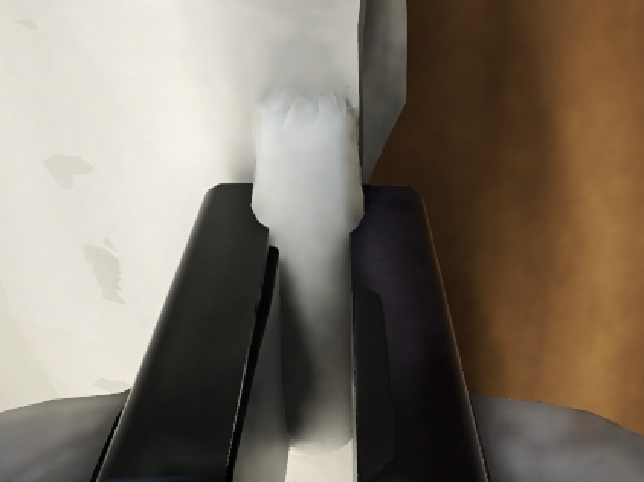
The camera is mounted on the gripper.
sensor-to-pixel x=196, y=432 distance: 5 centimetres
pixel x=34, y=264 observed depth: 10 centimetres
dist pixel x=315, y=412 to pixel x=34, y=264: 5 centimetres
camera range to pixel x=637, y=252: 13 centimetres
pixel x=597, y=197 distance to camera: 13 centimetres
